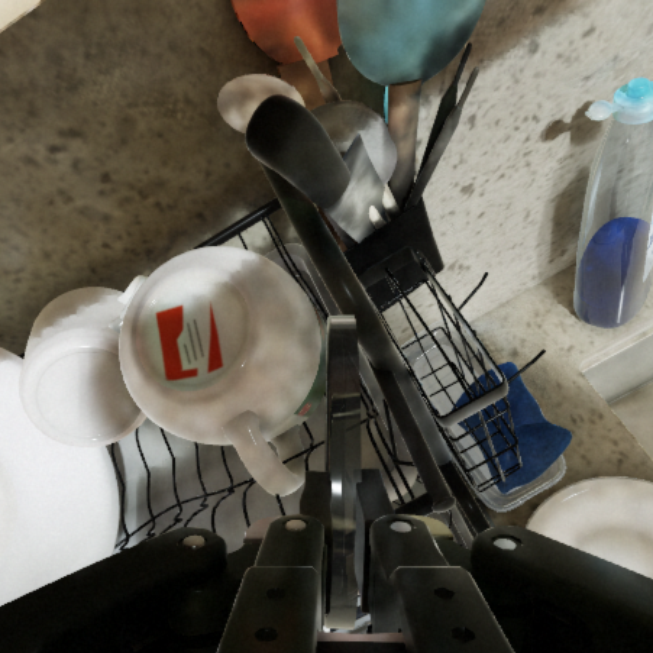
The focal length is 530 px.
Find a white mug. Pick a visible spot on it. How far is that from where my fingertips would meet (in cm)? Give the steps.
Where the fingertips would meet: at (341, 503), depth ~ 15.2 cm
White mug: at (232, 316), depth ~ 27.7 cm
Forward = object depth - fingertip depth = 27.7 - 15.2 = 12.5 cm
Right of the fingertips ~ -5.3 cm
Down from the fingertips ~ -6.0 cm
Straight-line distance = sqrt(forward**2 + right**2 + down**2) = sqrt(12.5**2 + (-5.3)**2 + (-6.0)**2) = 14.8 cm
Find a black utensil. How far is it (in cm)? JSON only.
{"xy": [316, 158], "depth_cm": 22.2}
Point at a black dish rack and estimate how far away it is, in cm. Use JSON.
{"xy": [368, 262], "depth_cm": 40.2}
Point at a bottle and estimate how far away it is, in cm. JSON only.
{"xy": [616, 219], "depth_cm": 44.7}
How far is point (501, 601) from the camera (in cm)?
9.5
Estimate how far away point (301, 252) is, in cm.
42.8
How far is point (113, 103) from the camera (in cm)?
32.4
